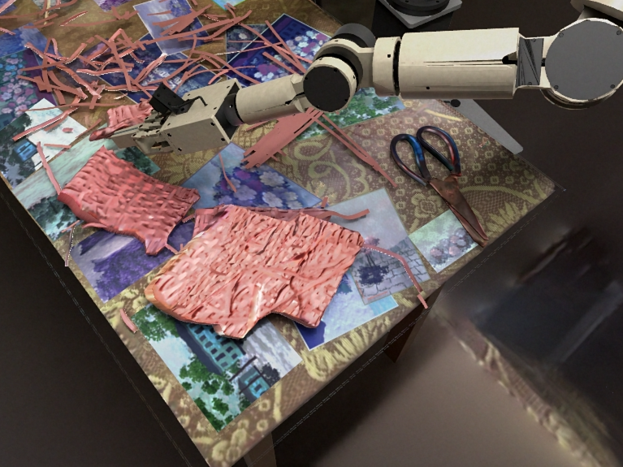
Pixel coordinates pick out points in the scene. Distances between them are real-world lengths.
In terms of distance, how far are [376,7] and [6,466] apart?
1.357 meters

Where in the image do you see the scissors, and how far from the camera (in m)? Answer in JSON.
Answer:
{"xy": [460, 203], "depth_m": 0.794}

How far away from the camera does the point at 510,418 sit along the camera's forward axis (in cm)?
139.5

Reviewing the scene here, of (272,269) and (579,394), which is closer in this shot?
(272,269)

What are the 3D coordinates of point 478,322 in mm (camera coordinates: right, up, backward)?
(458, -245, -1524)

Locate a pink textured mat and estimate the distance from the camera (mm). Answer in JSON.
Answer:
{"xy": [117, 196], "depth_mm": 768}

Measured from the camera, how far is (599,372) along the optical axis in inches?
57.64

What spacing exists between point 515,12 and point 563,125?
591mm

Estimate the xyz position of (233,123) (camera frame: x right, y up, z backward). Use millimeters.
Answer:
(-93, 130, -649)

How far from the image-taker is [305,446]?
1.344 m

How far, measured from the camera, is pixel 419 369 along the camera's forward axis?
145.2cm

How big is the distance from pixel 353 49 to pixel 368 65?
2.4cm

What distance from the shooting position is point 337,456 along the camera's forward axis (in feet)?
4.380

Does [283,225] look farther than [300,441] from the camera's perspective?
No

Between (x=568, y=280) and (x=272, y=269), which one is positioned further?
(x=568, y=280)

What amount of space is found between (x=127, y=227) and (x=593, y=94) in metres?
0.581

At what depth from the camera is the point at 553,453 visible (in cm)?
135.6

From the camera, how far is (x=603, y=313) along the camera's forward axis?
5.089 ft

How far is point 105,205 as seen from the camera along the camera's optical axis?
75.8 cm
